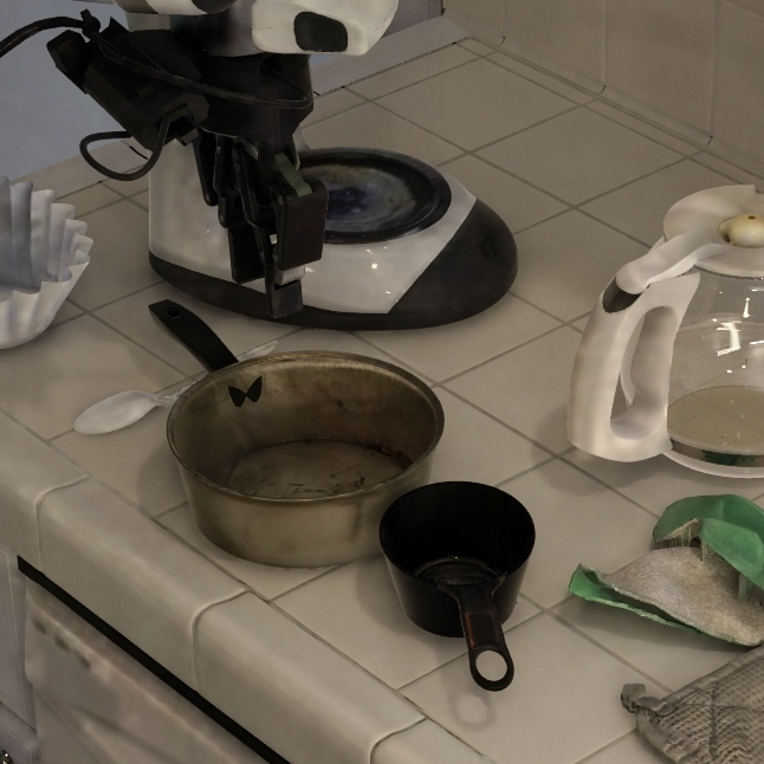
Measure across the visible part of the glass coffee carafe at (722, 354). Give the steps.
Physical size ≈ 17.6 cm
Endpoints: (706, 472), (747, 184)
Size in the image = √((747 - 706)² + (472 - 184)²) = 291 px
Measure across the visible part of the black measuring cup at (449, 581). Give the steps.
Physical size ≈ 7.3 cm
Endpoints: (390, 572), (518, 592)
Size in the image = √((518 - 390)² + (592 - 572)²) = 130 px
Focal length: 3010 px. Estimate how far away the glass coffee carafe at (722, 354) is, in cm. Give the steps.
Depth = focal length · physical size / size in the image = 3010 · 17.6 / 291 = 182.0 cm
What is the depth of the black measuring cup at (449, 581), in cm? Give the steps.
Depth = focal length · physical size / size in the image = 3010 · 7.3 / 130 = 169.0 cm
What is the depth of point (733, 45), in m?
2.116
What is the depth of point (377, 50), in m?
2.303
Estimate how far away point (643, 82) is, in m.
2.205
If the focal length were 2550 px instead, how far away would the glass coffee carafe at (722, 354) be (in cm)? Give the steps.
Depth = focal length · physical size / size in the image = 2550 · 17.6 / 291 = 154.2 cm
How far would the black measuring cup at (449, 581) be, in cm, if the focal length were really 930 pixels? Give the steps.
Depth = focal length · physical size / size in the image = 930 · 7.3 / 130 = 52.2 cm
